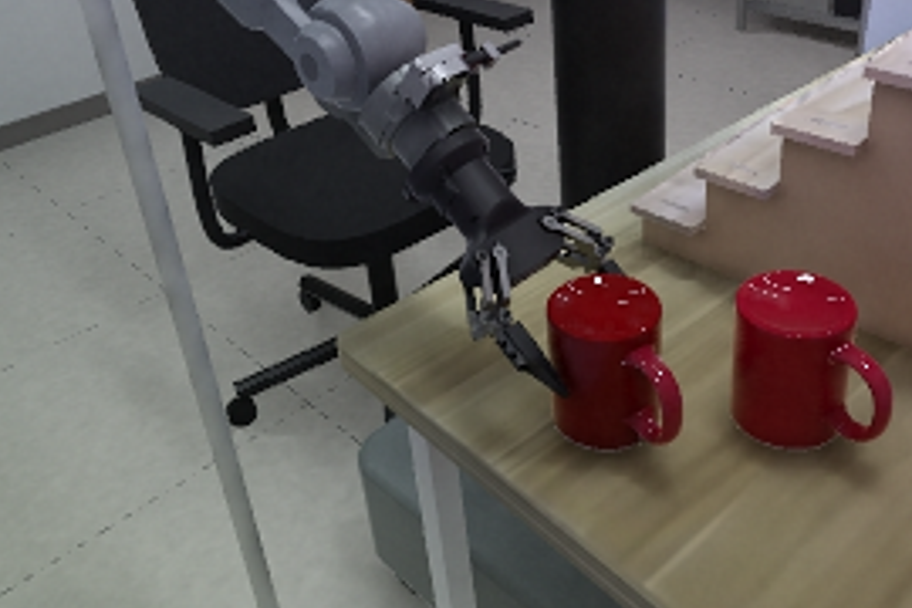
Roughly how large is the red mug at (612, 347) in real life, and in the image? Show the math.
Real span ≈ 11.9 cm
Edges: (608, 274), (619, 448)
Span in pixels = √((619 - 608)² + (448 - 274)²) = 174 px
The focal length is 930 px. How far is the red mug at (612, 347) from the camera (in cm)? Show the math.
Distance = focal length × real span / span in pixels = 930 × 11.9 / 174 = 63.6 cm
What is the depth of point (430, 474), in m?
0.831
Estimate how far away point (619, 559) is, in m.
0.563
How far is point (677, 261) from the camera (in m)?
0.843
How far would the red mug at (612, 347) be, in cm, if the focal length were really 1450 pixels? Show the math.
Distance = focal length × real span / span in pixels = 1450 × 11.9 / 174 = 99.2 cm
